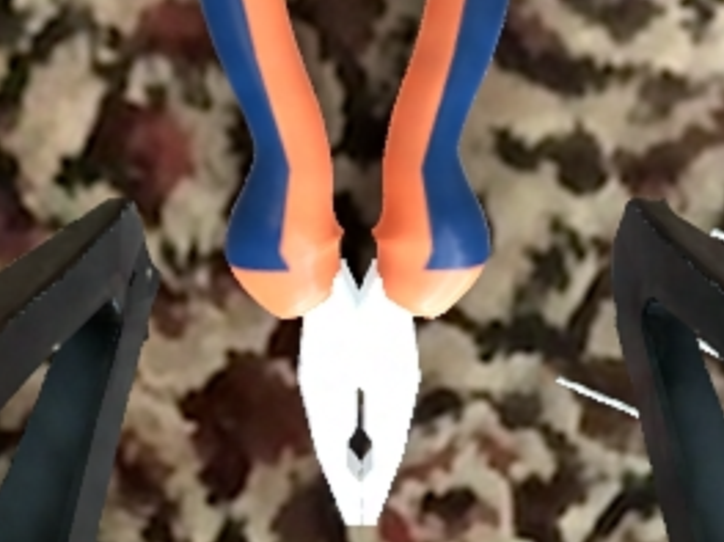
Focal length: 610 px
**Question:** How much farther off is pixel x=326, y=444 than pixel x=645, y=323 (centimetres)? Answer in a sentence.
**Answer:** The gap is 4.7 cm.

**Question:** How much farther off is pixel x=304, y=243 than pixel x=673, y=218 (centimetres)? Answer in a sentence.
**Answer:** The gap is 3.2 cm.

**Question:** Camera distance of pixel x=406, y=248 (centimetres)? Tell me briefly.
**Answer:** 11.3 cm or so.

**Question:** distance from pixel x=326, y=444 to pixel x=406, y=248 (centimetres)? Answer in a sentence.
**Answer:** My estimate is 4.4 cm.

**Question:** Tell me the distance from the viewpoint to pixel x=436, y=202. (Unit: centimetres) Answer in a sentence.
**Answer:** Pixel x=436, y=202 sits about 10.9 cm away.

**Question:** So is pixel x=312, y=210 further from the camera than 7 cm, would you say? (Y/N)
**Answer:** Y

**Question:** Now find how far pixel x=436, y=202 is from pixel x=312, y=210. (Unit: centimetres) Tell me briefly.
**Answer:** Around 2.3 cm.

